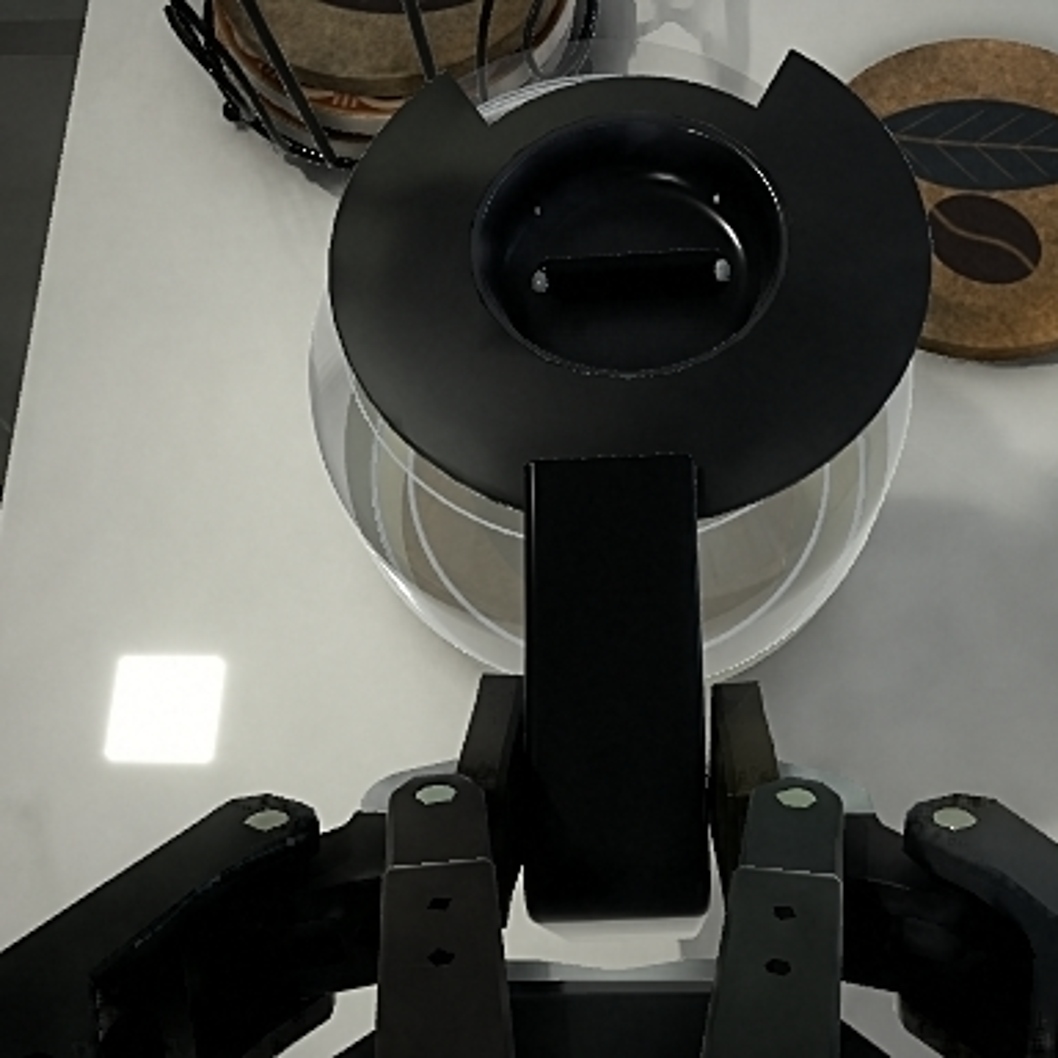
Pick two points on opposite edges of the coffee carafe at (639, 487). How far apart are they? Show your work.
Physical size: about 10.3 cm
Opposite edges: (314, 431), (870, 528)
Apparent size = sqrt((870 - 314)^2 + (528 - 431)^2) = 564 px
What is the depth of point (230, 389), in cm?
35.7
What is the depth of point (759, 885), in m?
0.138
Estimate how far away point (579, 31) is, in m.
0.394
